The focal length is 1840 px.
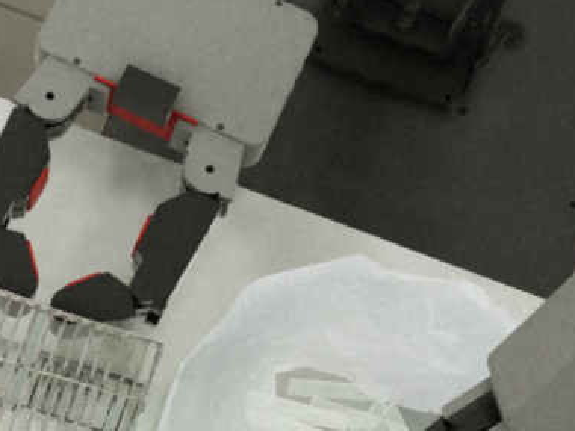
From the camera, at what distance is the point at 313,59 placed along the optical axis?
6.490 ft

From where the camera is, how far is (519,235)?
1.96 metres

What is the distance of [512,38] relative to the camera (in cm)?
202.9

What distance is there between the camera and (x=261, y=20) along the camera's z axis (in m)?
1.30

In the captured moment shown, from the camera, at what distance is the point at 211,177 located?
1.25 meters

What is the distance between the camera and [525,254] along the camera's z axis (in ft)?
6.42

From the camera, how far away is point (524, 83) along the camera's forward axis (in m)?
2.02

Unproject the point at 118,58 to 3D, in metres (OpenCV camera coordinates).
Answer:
(-0.117, -0.109, 1.268)

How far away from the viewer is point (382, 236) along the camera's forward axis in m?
1.94

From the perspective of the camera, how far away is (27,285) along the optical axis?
1.21 meters

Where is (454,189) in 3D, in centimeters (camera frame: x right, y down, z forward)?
(17.6, -2.8, 196.5)

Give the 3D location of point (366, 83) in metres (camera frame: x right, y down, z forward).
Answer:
(0.085, -0.142, 1.986)
